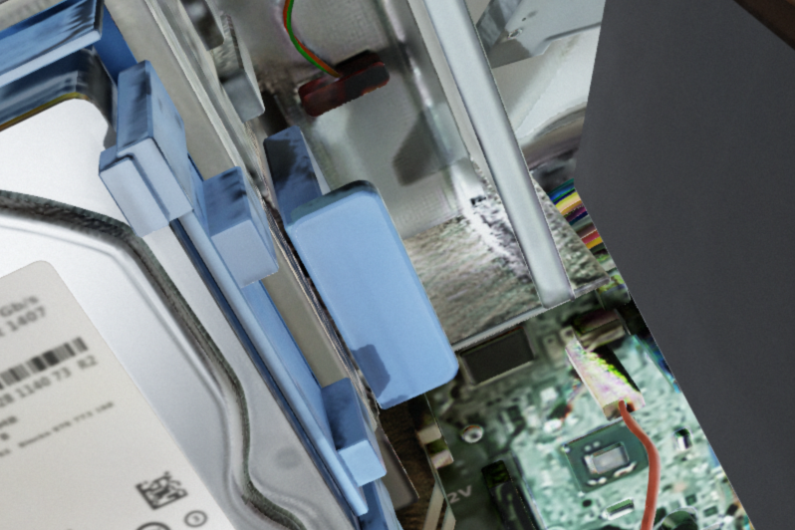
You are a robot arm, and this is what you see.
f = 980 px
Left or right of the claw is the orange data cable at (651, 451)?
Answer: Hmm, right.
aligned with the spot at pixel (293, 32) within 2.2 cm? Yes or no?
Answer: no
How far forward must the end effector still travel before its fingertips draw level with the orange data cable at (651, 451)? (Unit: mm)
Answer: Something like 116 mm.
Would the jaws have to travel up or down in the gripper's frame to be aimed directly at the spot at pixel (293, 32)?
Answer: Shift down.
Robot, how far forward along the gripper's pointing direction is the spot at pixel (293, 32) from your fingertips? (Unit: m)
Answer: 0.141 m.
